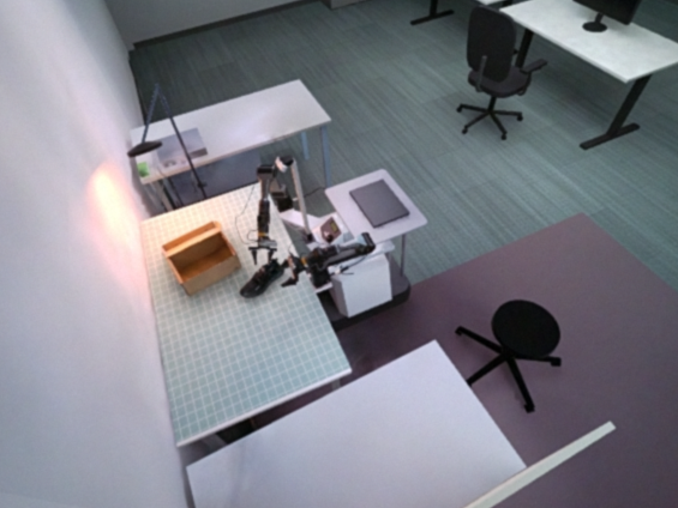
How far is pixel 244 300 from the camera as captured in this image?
2.079m

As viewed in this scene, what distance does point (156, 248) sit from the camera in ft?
7.620

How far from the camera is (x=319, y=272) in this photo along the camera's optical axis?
6.534ft

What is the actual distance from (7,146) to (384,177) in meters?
1.832

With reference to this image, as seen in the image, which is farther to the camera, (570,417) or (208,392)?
(570,417)

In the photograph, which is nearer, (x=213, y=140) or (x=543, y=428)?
(x=543, y=428)

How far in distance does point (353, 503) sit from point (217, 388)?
745 mm

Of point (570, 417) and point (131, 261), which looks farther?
point (570, 417)

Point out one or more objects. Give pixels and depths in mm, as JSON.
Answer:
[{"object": "laptop computer", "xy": [376, 210], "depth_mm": 2309}, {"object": "brown cardboard shoe box", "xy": [208, 246], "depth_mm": 2233}, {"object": "black shoe", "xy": [252, 289], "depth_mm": 2063}]

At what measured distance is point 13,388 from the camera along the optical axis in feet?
2.754

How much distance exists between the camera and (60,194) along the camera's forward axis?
146.0 cm

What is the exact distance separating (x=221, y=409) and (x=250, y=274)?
71.2cm

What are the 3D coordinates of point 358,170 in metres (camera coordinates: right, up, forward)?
(0.173, 0.777, 3.763)

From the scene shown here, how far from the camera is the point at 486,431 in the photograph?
64.70 inches

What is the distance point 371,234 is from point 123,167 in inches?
67.52

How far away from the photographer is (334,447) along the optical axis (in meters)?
1.631

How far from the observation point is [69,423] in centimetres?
98.8

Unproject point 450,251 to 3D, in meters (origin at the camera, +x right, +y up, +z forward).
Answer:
(0.858, 0.025, 3.144)
